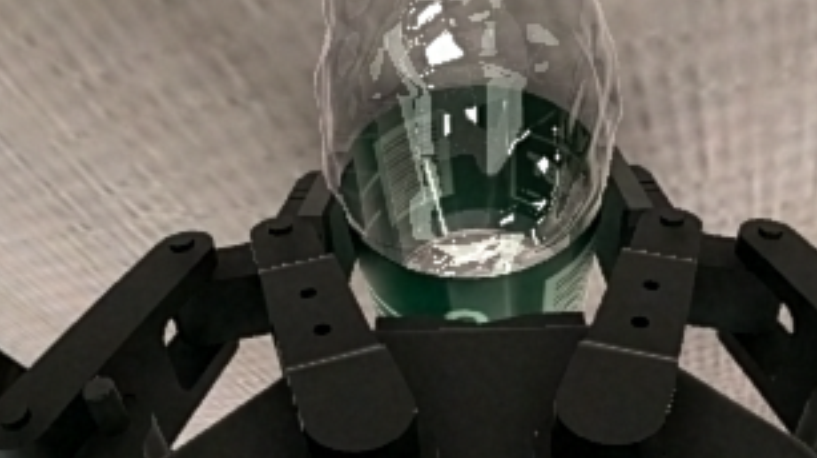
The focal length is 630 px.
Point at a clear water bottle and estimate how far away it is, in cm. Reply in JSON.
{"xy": [416, 73], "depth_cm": 9.0}
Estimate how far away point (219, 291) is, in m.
0.107
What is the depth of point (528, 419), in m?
0.070
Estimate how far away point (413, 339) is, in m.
0.085
